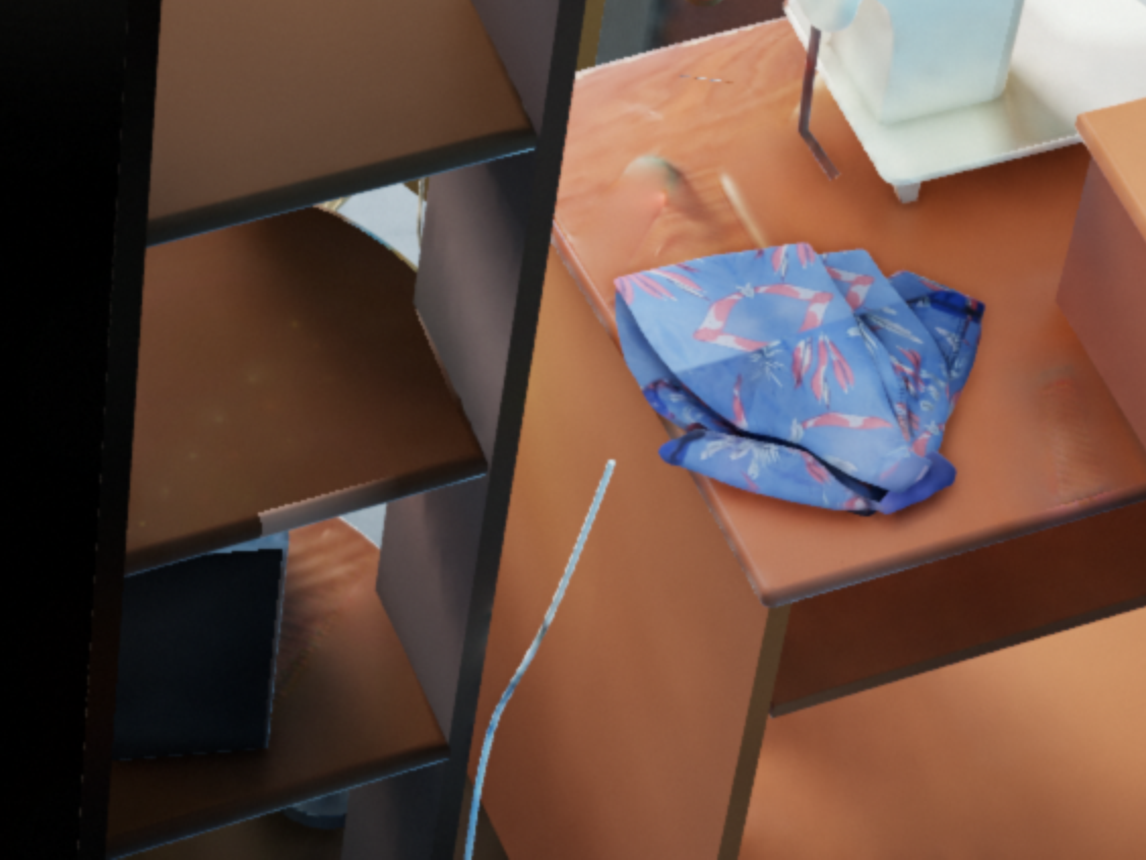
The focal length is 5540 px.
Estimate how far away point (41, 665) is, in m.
3.106
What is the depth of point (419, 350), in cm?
334.7
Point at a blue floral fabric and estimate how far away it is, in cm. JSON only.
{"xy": [797, 326], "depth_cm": 368.1}
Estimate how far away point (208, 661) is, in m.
3.409
